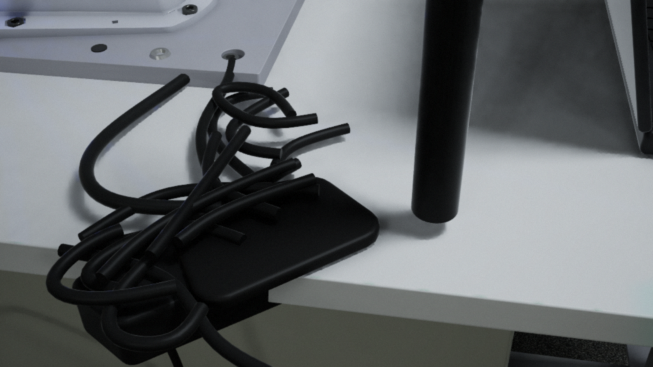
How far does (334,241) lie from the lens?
403 millimetres

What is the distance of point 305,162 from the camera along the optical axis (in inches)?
18.69

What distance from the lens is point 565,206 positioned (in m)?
0.435

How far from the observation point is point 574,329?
0.382 m

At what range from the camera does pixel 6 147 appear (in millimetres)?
495

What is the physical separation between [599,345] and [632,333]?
3.350ft

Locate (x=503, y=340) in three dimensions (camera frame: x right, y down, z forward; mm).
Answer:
(112, 99, 480)

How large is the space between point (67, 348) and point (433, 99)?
1.186ft

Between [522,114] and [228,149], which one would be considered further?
[522,114]

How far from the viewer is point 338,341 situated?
510mm

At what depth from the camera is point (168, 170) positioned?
1.546 ft

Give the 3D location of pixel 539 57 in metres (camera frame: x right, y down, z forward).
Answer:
(0.161, -0.095, 0.573)

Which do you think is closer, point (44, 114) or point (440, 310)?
point (440, 310)

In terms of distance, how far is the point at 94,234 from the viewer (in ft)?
1.298

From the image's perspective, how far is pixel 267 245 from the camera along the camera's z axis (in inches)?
15.79

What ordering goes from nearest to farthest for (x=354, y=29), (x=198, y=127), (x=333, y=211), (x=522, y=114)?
(x=333, y=211) → (x=198, y=127) → (x=522, y=114) → (x=354, y=29)

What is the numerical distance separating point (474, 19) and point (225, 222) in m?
0.172

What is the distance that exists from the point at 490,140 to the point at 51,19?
13.90 inches

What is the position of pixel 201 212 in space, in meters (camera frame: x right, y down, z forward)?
(-0.069, 0.016, 0.419)

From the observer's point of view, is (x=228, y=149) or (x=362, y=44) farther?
(x=362, y=44)

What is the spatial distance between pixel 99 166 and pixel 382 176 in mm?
177

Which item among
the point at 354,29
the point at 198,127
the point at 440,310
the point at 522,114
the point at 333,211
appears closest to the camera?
the point at 440,310

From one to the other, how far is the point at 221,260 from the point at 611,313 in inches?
7.75
